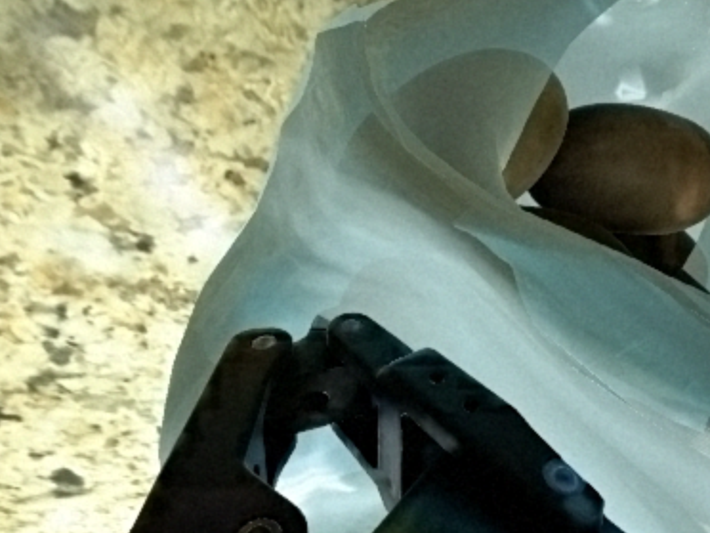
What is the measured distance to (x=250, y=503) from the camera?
0.251 ft

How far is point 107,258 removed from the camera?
199 mm

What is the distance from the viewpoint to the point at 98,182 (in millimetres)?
173

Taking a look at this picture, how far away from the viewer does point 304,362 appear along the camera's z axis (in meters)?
0.114

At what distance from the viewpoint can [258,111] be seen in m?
0.153

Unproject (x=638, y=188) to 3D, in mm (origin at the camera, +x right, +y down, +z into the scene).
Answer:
(87, -25, 125)

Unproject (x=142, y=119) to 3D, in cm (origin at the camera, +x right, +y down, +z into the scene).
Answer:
(-6.6, -5.1, 15.5)

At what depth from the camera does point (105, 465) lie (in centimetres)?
30.8

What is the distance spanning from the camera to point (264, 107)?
152mm

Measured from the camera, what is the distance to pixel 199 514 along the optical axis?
0.076 m

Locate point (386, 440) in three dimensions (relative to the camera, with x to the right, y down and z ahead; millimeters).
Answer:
(8, 31, 99)

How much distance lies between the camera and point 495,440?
75 millimetres
